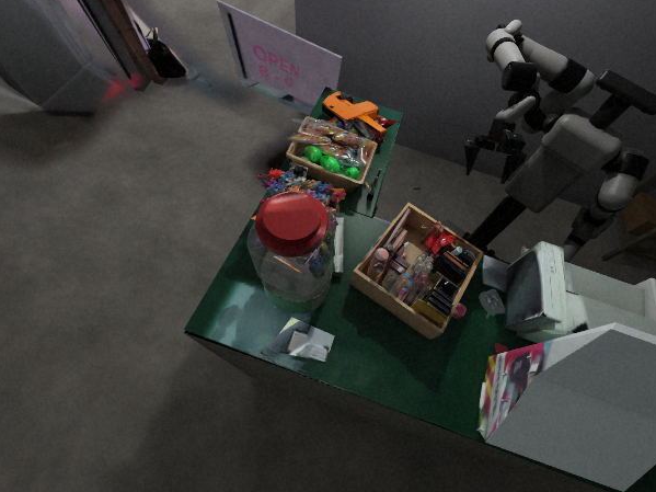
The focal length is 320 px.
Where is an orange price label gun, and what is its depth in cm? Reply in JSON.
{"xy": [344, 109], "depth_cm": 112.2}
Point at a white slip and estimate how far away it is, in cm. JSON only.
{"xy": [299, 339], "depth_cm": 78.7}
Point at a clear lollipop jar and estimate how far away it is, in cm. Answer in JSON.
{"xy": [306, 267], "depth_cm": 58.0}
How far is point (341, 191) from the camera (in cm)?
89.6
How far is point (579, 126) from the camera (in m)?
0.988
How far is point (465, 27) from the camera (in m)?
1.834
